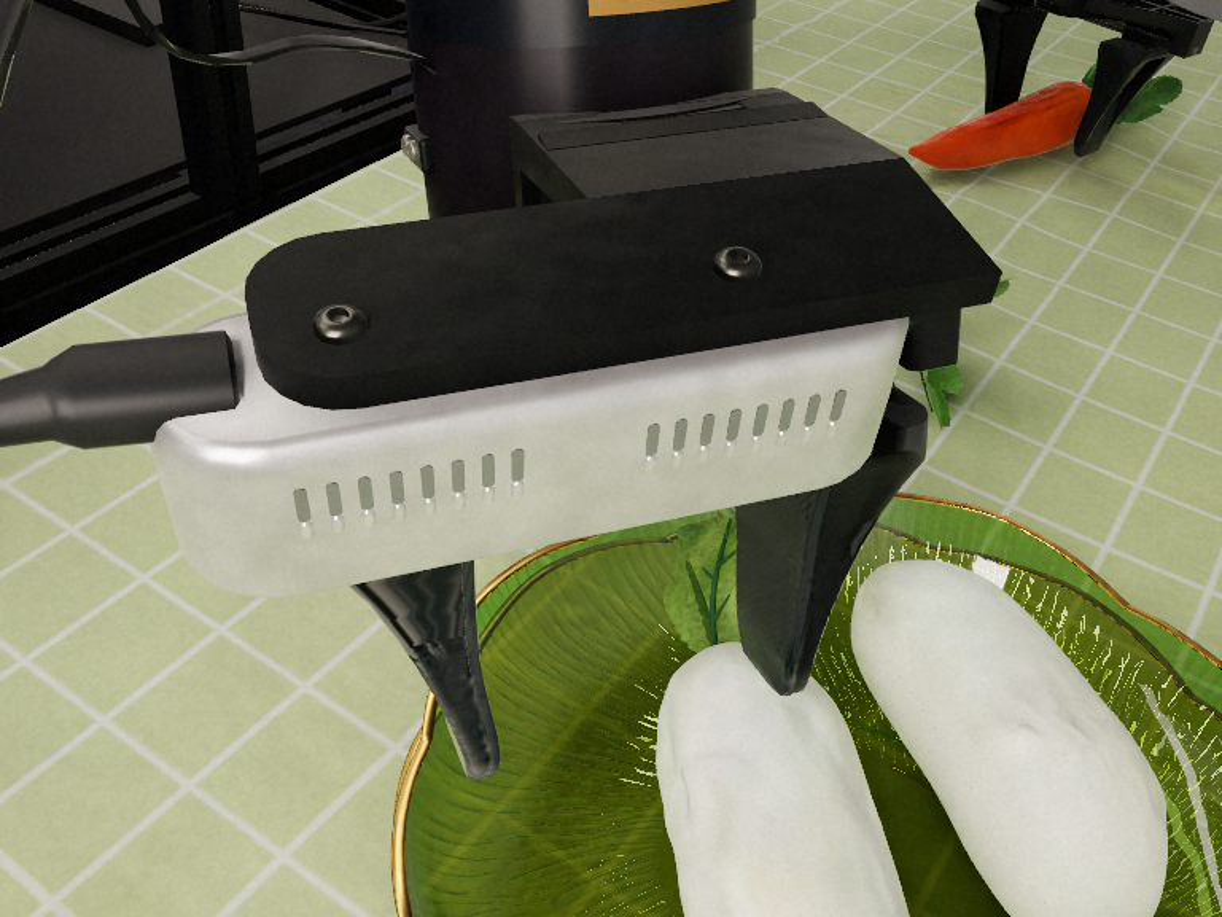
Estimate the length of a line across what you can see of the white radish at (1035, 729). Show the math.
Actual span ≈ 5.1 cm
Edge pixels: (934, 791), (1096, 693)
Span in pixels = √((1096 - 934)² + (791 - 693)²) = 189 px
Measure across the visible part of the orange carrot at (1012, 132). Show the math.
Actual span ≈ 3.3 cm
Edge pixels: (1002, 108), (1023, 157)
Span in pixels = √((1023 - 1002)² + (157 - 108)²) = 53 px
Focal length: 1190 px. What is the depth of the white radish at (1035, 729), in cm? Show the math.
Depth = focal length × actual span / span in pixels = 1190 × 5.1 / 189 = 32.1 cm
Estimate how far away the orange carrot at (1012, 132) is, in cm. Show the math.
Depth = focal length × actual span / span in pixels = 1190 × 3.3 / 53 = 74.1 cm
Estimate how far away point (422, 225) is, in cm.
13.8
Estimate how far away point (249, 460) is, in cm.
11.8
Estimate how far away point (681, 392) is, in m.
0.130
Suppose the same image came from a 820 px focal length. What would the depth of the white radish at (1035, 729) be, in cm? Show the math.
Depth = focal length × actual span / span in pixels = 820 × 5.1 / 189 = 22.1 cm
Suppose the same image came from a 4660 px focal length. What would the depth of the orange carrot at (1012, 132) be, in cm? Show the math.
Depth = focal length × actual span / span in pixels = 4660 × 3.3 / 53 = 290.2 cm
